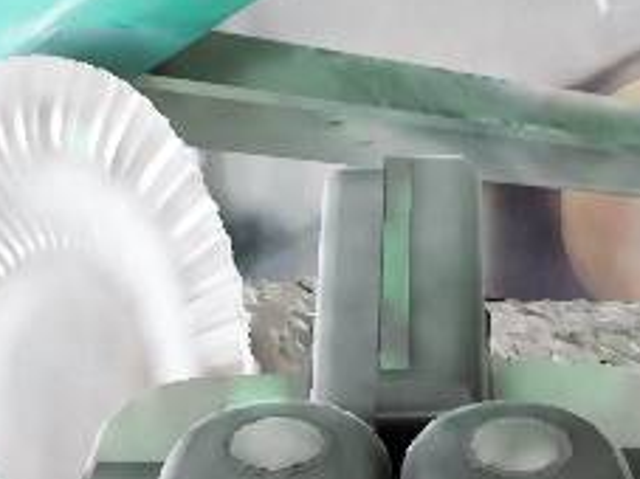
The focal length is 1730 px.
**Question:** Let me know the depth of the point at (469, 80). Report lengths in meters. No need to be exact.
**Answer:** 0.79

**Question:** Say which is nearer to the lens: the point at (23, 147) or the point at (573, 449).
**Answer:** point at (573, 449)

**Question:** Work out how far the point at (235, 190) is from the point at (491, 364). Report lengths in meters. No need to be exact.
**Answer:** 1.65

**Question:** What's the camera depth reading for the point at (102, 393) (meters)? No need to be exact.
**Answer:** 0.53

